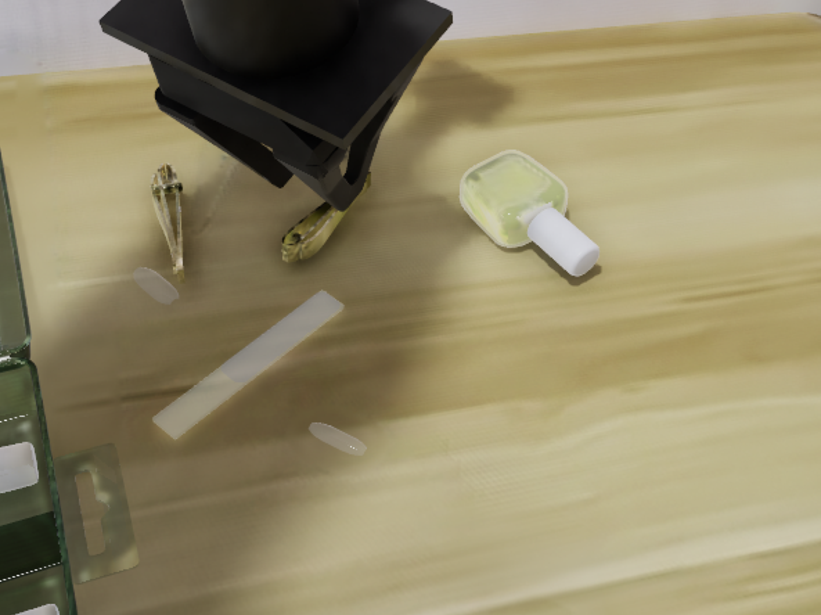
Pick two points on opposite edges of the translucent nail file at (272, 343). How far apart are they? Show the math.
Actual size ≈ 8.4 cm
Edges: (163, 429), (333, 297)
Apparent size = √((333 − 163)² + (429 − 297)²) = 215 px
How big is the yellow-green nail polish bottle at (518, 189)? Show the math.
Actual size ≈ 3.8 cm
Edges: (476, 224), (545, 169)
Apparent size = √((545 − 476)² + (224 − 169)²) = 88 px
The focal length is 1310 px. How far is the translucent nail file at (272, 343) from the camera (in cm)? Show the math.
Distance = focal length × actual size / apparent size = 1310 × 8.4 / 215 = 51.2 cm
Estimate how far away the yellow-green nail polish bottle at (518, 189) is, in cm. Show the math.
Distance = focal length × actual size / apparent size = 1310 × 3.8 / 88 = 56.6 cm
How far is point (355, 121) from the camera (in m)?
0.424
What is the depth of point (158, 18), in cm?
44.9
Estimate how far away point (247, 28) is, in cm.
41.4
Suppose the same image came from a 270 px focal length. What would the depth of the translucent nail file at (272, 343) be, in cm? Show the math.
Distance = focal length × actual size / apparent size = 270 × 8.4 / 215 = 10.5 cm
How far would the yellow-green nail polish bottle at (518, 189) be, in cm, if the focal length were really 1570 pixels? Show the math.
Distance = focal length × actual size / apparent size = 1570 × 3.8 / 88 = 67.8 cm
